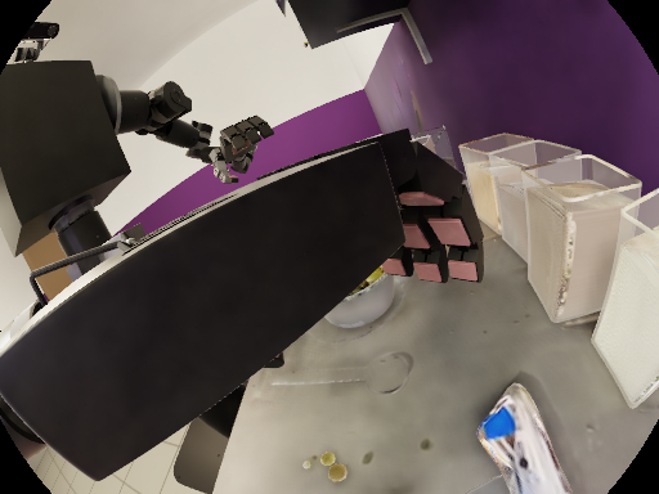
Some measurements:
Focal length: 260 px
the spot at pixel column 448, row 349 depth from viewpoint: 22.3 cm
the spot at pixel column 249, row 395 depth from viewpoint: 26.9 cm
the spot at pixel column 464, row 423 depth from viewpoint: 15.2 cm
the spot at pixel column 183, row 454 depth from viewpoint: 59.3 cm
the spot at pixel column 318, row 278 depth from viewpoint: 6.5 cm
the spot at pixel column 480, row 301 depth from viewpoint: 25.3 cm
